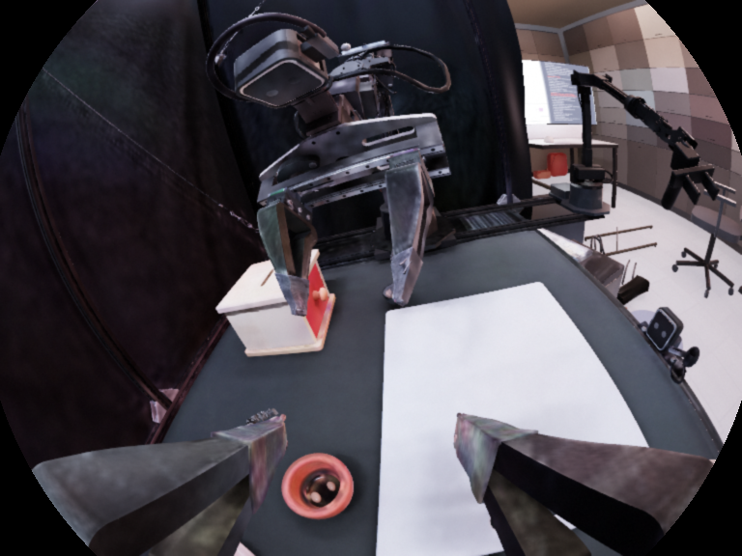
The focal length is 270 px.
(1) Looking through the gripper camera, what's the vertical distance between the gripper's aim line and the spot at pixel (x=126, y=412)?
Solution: Down by 17.2 centimeters
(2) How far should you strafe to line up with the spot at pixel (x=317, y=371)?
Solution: Left by 7.8 centimeters
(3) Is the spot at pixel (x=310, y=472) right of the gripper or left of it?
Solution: Left
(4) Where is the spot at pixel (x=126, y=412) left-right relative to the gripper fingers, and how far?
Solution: Left by 36.8 centimeters
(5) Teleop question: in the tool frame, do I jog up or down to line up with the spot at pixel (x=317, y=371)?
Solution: Down
